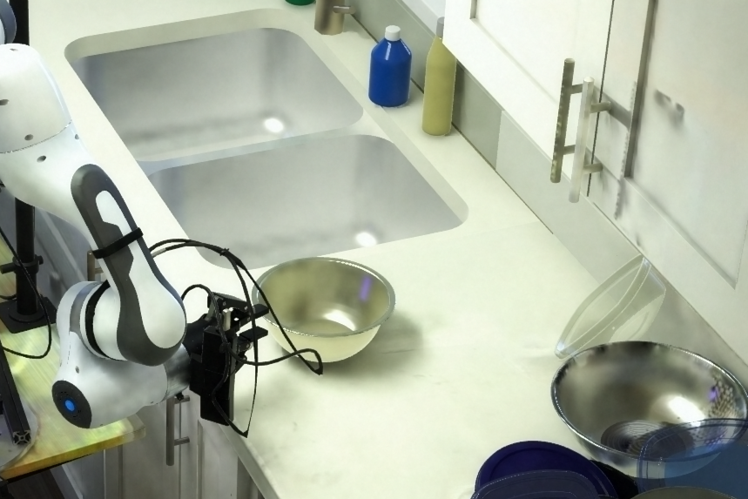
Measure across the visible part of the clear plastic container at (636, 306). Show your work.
Real size: about 17.3 cm
Edges: (564, 359), (657, 277)
Apparent size = sqrt((657 - 564)^2 + (359 - 277)^2) = 124 px
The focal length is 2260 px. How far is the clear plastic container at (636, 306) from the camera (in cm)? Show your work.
Distance from the camera = focal length * real size / apparent size = 2260 * 17.3 / 124 = 315.3 cm
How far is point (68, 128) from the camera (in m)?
2.72
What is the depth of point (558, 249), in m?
3.40
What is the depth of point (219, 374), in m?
2.87
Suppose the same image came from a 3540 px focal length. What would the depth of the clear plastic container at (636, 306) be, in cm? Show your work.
Distance from the camera = focal length * real size / apparent size = 3540 * 17.3 / 124 = 493.9 cm
